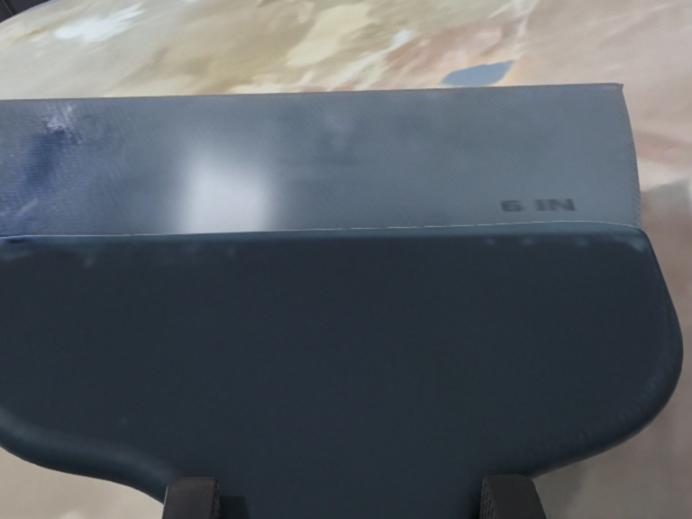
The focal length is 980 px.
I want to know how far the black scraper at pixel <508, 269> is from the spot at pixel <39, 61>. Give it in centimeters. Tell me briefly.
About 38.1 centimetres apart.

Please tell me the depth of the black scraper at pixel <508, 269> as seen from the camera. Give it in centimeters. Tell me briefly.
About 20.2 centimetres.

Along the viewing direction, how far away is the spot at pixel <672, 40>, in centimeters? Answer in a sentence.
The camera is 33.0 centimetres from the spot at pixel <672, 40>.

